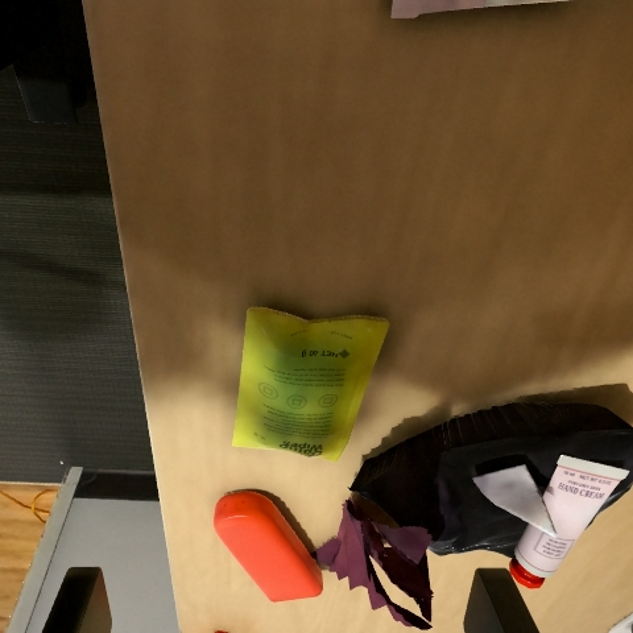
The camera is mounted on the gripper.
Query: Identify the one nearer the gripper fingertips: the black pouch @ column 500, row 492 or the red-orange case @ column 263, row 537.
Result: the black pouch
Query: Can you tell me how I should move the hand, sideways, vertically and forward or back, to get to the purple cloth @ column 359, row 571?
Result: right: 49 millimetres, down: 148 millimetres, forward: 114 millimetres
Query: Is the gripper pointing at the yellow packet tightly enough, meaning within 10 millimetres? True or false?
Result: false
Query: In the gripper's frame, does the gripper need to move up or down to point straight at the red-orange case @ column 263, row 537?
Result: down
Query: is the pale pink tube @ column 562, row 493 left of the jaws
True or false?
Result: false
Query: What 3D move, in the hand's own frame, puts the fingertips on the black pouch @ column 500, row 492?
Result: right: 103 millimetres, down: 59 millimetres, forward: 83 millimetres
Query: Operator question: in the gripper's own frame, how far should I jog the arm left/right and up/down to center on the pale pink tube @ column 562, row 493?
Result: right: 131 millimetres, down: 59 millimetres
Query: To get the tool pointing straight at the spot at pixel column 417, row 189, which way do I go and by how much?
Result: right: 50 millimetres, up: 77 millimetres
